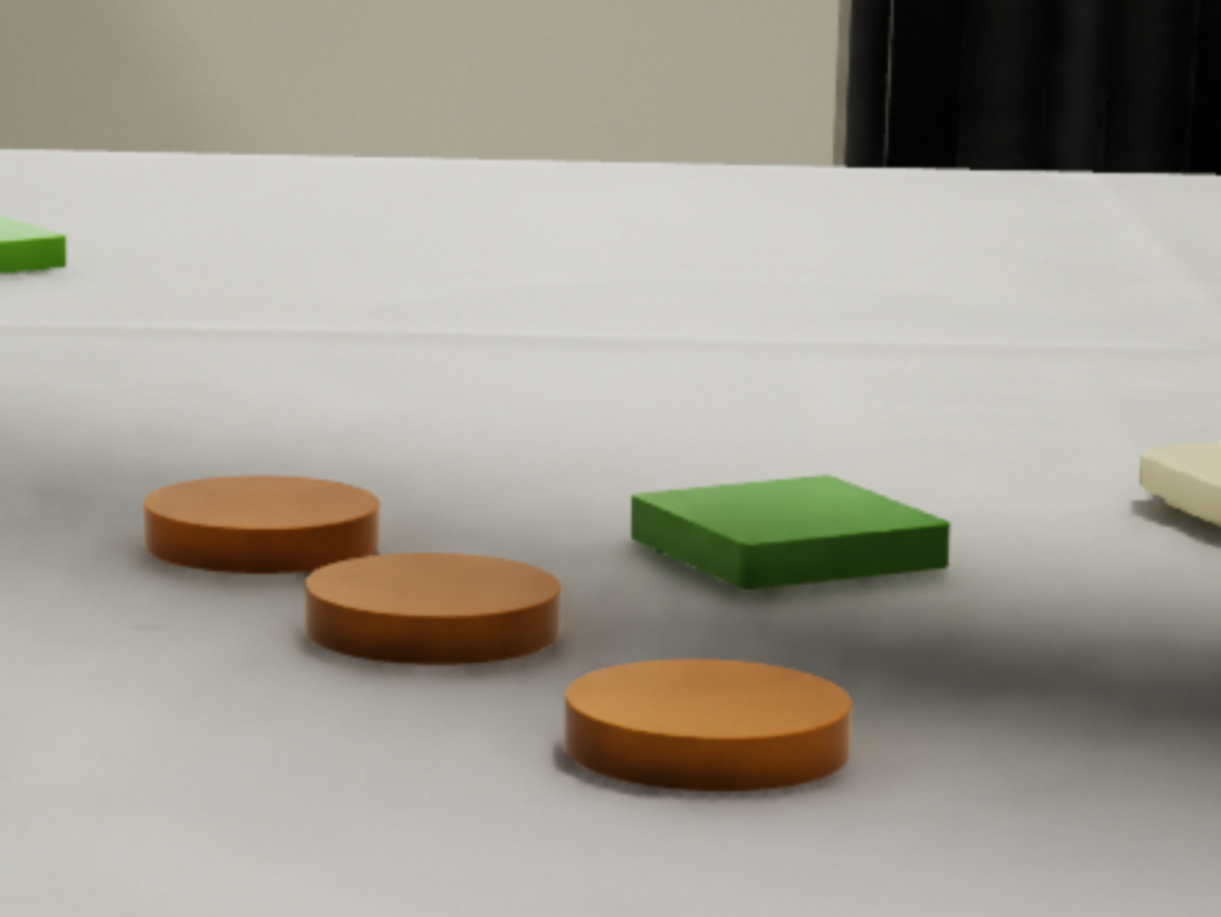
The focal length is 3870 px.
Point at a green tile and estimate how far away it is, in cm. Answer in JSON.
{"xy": [789, 546], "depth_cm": 40.3}
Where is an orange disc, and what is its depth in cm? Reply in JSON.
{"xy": [402, 627], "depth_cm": 37.2}
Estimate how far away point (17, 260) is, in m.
0.585
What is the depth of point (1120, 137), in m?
0.887
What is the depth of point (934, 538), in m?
0.410
